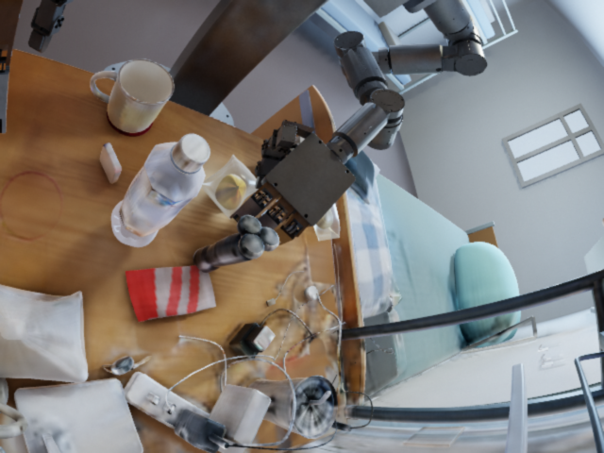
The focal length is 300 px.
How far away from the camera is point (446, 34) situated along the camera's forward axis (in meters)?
0.555

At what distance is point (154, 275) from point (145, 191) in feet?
0.519

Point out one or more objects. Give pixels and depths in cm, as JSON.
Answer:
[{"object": "translucent square packet", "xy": [226, 190], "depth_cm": 47.0}, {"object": "red white striped packet", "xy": [152, 297], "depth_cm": 35.0}, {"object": "white cup", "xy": [126, 113], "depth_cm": 35.0}, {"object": "water bottle", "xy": [160, 204], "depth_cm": 26.0}, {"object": "dark grey gadget", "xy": [233, 244], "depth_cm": 34.4}]

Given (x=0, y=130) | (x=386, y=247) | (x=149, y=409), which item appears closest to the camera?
(x=0, y=130)

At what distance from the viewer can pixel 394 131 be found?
51.7 centimetres

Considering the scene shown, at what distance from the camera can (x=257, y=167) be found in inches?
19.03

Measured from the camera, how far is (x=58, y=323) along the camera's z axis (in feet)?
0.708

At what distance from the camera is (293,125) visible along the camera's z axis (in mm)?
408

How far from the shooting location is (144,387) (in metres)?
0.286

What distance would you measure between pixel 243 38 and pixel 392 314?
0.939 metres

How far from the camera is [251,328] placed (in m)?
0.419

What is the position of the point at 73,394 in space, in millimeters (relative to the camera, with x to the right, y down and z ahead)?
(-252, 185, 230)

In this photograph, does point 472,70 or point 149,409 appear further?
point 472,70

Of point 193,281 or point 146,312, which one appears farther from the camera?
point 193,281

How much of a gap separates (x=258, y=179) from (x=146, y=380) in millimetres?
346

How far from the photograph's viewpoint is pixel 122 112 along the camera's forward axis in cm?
34.9

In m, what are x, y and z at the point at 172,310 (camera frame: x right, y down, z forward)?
(-0.170, 0.111, 0.362)

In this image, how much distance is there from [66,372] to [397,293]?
929 millimetres
